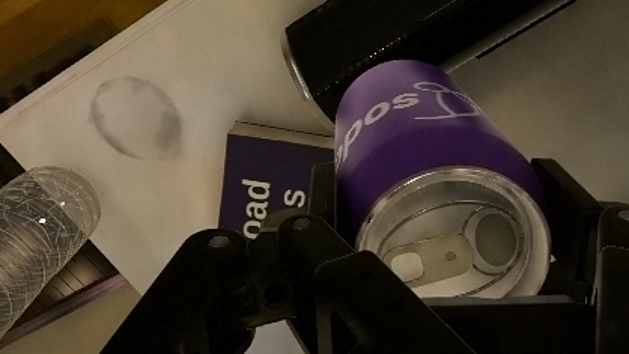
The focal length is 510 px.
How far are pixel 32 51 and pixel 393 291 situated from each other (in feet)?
3.697

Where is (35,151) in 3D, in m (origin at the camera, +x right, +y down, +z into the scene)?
(-0.199, -0.020, 0.380)

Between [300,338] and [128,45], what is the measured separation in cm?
28.5

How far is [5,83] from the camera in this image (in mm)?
1050

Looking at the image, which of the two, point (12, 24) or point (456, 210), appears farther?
point (12, 24)

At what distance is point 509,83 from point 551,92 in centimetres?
3.1

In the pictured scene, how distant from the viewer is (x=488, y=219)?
0.441 ft

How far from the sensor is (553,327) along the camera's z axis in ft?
0.287

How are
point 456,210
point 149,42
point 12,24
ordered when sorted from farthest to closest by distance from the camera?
point 12,24 > point 149,42 > point 456,210

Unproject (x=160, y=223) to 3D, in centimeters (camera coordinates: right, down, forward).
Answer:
(-11.6, 3.4, 40.1)

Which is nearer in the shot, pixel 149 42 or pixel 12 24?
pixel 149 42

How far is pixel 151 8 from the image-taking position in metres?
0.975

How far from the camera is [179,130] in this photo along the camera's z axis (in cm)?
36.8

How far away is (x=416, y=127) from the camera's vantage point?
0.141 meters

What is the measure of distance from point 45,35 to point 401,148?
1062mm

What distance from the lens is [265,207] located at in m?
0.359

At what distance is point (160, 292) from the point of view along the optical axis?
99mm

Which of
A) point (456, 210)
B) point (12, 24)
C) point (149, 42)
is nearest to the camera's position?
point (456, 210)

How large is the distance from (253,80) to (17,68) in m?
0.887

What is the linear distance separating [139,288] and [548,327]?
1.276ft

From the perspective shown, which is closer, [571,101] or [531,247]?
[531,247]

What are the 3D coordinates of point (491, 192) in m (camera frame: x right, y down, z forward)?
(0.047, 0.004, 0.131)

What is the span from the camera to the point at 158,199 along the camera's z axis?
392mm
